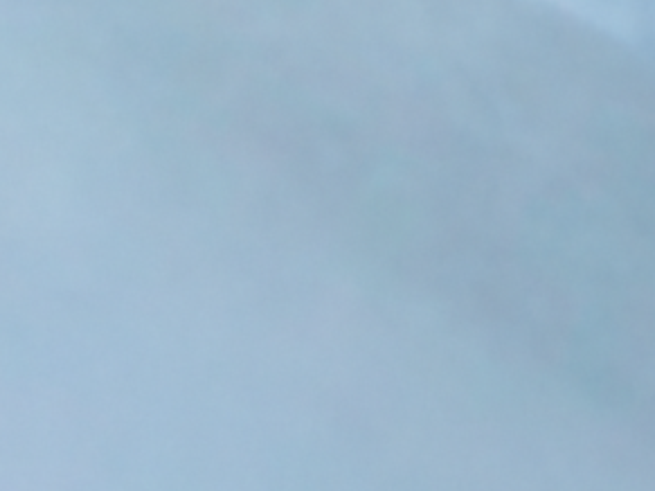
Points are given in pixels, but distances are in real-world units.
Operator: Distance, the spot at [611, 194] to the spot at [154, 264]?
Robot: 9.6 centimeters.
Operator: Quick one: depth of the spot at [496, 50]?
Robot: 89.0 centimeters.
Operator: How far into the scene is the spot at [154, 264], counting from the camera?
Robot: 86.6 centimeters.
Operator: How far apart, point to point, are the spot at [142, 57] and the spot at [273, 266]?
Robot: 4.8 centimeters.
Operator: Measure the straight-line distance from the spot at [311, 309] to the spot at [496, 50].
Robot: 6.3 centimeters.
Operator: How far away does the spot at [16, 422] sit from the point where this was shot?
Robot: 86.3 centimeters.
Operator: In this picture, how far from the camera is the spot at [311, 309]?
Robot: 87.7 centimeters.
